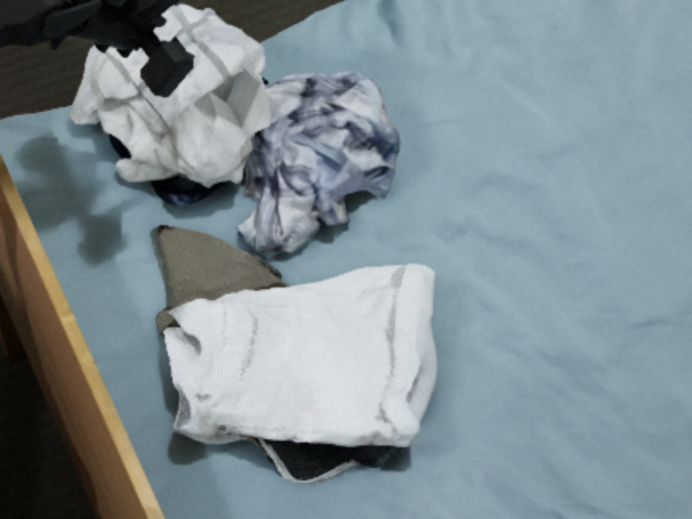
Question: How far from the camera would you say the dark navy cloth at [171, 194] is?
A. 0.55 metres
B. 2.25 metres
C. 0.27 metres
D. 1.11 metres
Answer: B.

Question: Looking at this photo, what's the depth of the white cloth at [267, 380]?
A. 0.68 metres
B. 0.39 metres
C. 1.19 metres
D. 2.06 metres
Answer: D.

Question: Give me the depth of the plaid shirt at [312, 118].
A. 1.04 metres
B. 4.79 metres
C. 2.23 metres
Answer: C.

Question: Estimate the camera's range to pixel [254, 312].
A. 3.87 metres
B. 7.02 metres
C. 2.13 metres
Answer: C.

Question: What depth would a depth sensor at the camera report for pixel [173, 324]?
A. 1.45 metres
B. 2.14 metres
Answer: B.

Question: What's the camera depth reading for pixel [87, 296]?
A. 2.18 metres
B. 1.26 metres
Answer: A.

